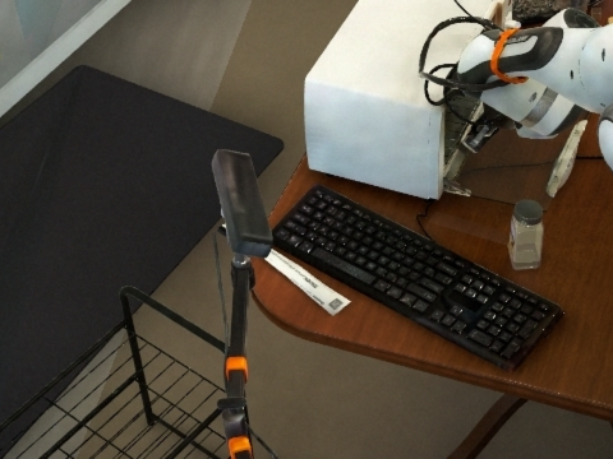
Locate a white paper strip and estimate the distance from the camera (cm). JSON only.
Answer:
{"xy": [326, 295], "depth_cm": 200.5}

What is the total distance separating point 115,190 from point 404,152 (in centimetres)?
142.8

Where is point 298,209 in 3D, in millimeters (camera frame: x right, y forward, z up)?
(-13, 2122, 31)

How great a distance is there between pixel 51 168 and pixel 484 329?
1762 mm

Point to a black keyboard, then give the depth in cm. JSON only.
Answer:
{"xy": [436, 284], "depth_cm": 199.0}

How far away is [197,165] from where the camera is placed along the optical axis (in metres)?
3.398

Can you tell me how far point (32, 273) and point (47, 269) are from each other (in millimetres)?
36

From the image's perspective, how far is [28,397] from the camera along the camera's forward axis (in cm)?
289.7

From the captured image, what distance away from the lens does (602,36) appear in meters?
1.580

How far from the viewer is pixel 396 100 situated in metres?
2.014

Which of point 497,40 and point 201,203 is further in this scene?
point 201,203

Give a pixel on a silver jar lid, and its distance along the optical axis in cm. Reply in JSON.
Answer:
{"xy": [530, 213], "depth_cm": 196.0}

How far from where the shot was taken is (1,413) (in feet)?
9.412

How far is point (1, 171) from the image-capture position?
3.417 m

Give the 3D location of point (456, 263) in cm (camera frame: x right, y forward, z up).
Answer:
(22.5, 201.2, -5.1)

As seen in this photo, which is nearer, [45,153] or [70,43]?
[45,153]

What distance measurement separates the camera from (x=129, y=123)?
3.528 metres

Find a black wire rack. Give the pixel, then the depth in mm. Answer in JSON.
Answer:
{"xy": [133, 291], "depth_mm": 2507}

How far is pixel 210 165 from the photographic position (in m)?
3.396

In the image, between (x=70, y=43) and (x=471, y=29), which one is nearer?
(x=471, y=29)

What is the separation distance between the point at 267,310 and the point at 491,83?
1.592 ft
